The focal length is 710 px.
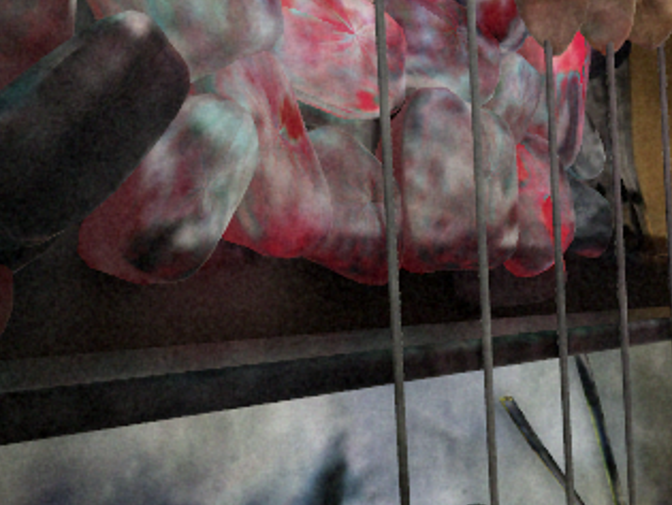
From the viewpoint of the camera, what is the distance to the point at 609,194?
1.089 ft

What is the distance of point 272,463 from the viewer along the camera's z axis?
390 mm

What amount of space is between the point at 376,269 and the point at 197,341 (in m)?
0.056

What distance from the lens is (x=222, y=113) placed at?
174 mm

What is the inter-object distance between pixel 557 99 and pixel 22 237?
19.6cm

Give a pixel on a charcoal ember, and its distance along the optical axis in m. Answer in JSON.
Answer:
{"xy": [272, 220], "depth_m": 0.191}

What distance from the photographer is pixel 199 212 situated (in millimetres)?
168

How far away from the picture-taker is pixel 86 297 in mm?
190

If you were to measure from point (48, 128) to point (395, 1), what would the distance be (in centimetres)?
12.8

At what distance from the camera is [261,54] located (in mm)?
188

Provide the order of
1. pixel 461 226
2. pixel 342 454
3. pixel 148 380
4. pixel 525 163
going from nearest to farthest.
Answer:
pixel 148 380 < pixel 461 226 < pixel 525 163 < pixel 342 454

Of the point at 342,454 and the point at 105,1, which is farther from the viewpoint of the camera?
the point at 342,454

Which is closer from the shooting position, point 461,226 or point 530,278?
point 461,226

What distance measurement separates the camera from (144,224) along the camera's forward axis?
161 mm

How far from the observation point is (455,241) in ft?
0.718

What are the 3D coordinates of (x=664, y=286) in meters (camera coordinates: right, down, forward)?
(0.172, 0.018, 0.356)

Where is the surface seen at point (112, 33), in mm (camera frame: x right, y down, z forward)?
(-43, -43, 144)

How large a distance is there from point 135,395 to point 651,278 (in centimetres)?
31.8
